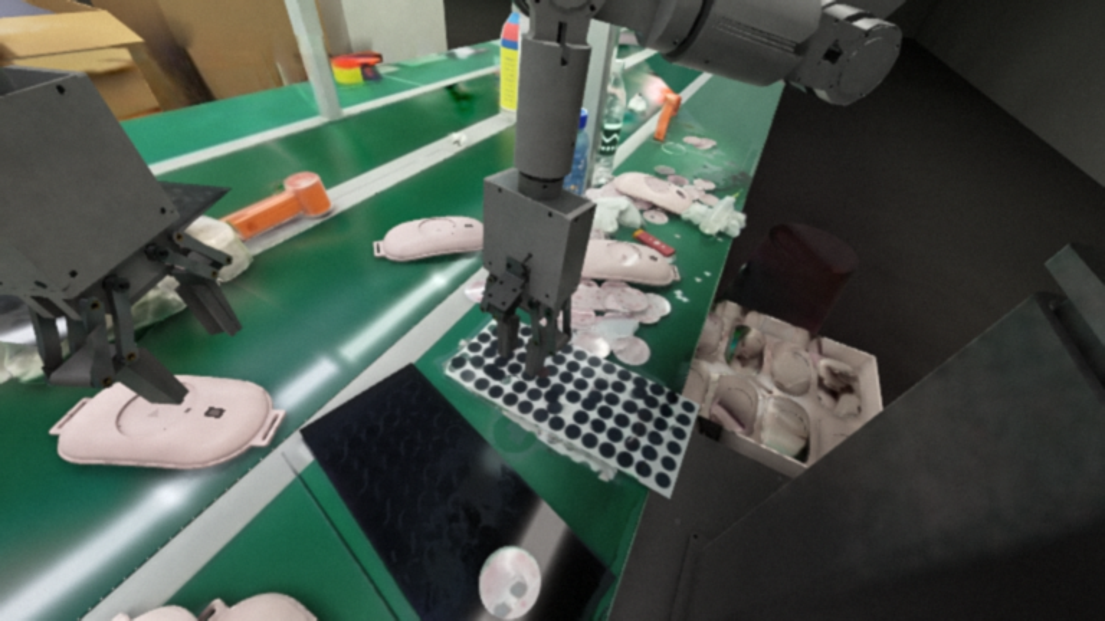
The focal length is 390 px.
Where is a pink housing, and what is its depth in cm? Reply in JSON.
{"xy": [229, 426], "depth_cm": 37.2}
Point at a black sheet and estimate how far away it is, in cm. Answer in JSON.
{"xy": [373, 444], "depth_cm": 38.8}
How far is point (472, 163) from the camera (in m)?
0.880
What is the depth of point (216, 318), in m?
0.339
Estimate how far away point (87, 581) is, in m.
0.299
